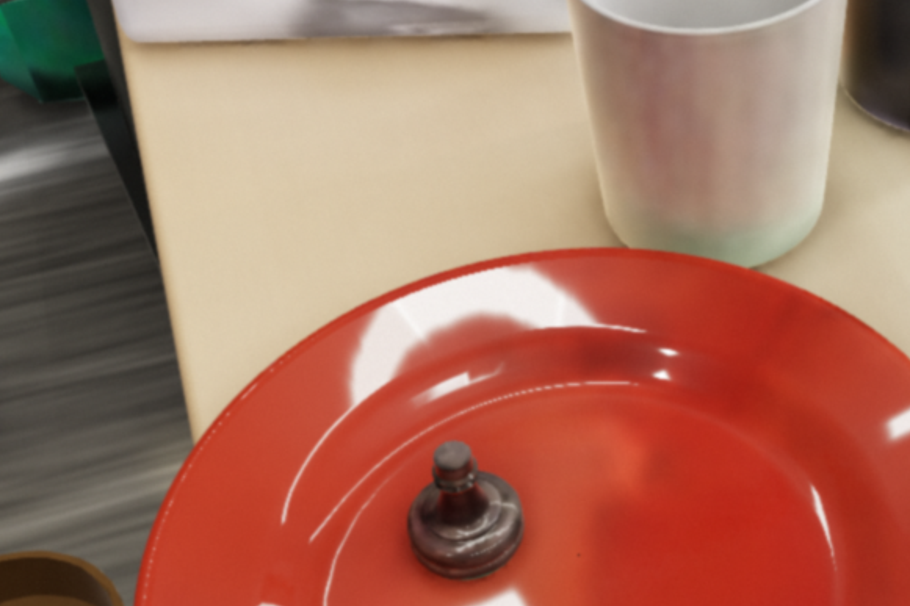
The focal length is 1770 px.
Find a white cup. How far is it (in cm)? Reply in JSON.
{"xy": [741, 180], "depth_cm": 61.5}
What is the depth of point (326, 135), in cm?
72.3
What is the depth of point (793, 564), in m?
0.543
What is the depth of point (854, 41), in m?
0.696
